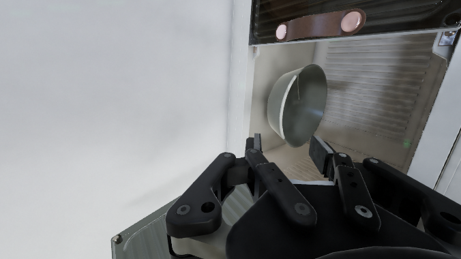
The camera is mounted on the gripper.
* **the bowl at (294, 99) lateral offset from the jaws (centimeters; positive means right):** 7
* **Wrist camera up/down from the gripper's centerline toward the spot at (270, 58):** up
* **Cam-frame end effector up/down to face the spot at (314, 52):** up
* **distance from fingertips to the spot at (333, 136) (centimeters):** 33
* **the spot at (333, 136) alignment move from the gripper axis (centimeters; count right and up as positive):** 18, -10
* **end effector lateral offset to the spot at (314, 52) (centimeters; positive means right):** 13
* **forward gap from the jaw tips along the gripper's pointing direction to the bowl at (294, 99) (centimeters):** 26
